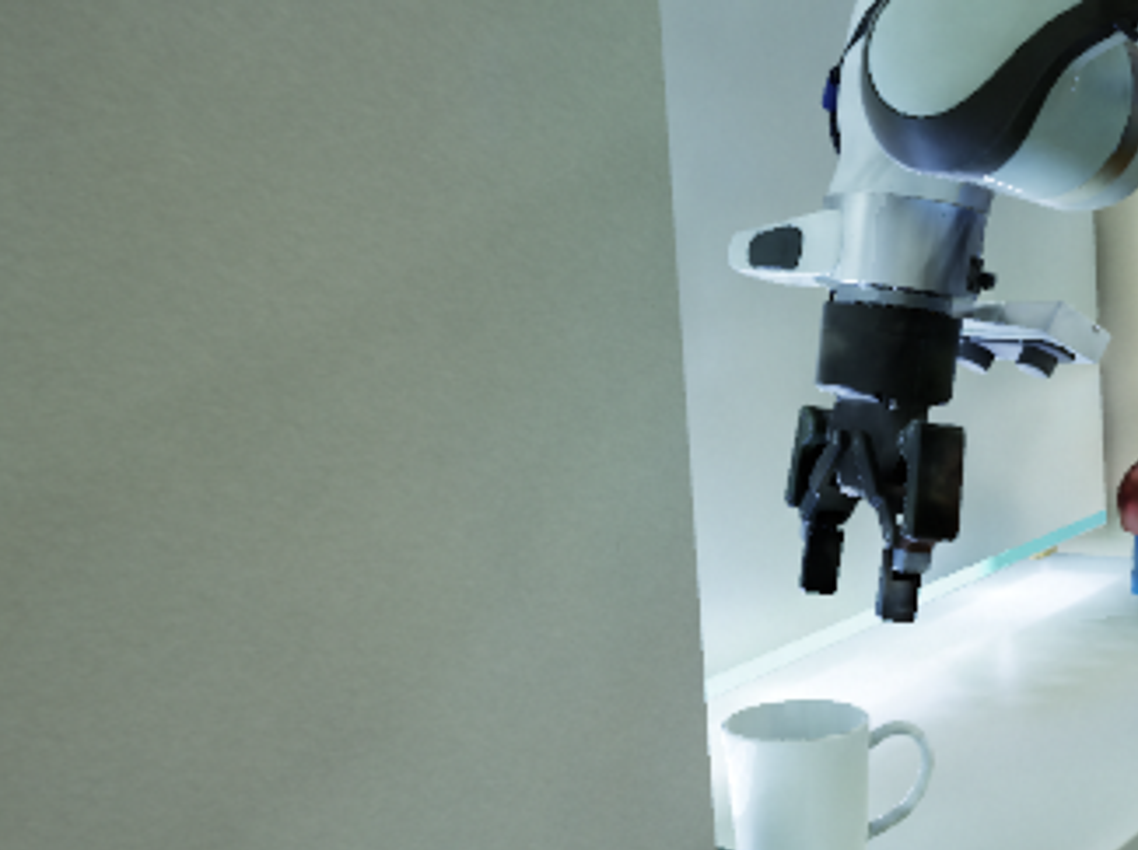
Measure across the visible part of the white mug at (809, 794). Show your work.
Actual span ≈ 12.2 cm
Edge pixels: (728, 794), (923, 794)
Span in the image = 923 − 728 = 195 px
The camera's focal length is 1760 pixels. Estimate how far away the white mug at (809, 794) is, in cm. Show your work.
Distance from the camera = focal length × actual span / span in the image = 1760 × 12.2 / 195 = 110.1 cm
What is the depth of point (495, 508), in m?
0.650
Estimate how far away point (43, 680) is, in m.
0.498
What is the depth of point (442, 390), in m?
0.624
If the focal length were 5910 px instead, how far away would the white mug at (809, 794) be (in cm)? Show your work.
Distance from the camera = focal length × actual span / span in the image = 5910 × 12.2 / 195 = 369.8 cm
